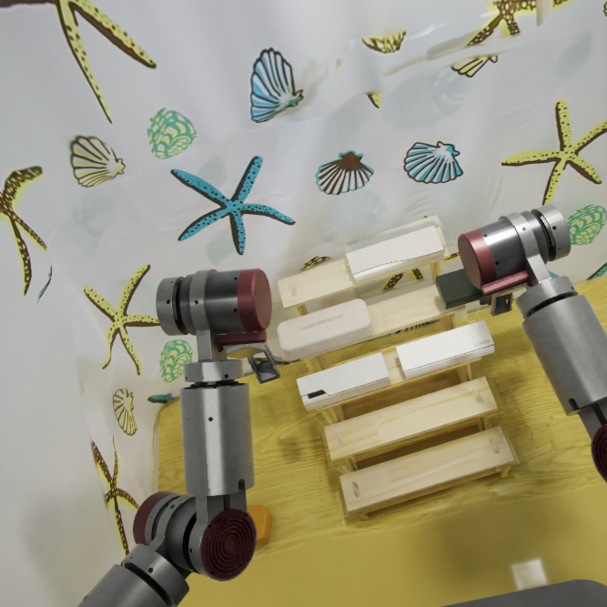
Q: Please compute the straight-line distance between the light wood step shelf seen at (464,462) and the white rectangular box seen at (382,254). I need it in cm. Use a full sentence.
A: The light wood step shelf seen at (464,462) and the white rectangular box seen at (382,254) sit about 38.9 cm from each other.
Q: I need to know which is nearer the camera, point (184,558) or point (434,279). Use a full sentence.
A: Of point (434,279) and point (184,558), the one nearer the lens is point (184,558).
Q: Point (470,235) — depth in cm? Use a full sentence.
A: Measured from the camera, point (470,235) is 69.9 cm away.
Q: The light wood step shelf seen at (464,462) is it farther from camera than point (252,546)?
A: yes
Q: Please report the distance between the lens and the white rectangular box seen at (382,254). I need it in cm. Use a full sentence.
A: From where the picture was taken, the white rectangular box seen at (382,254) is about 109.6 cm away.
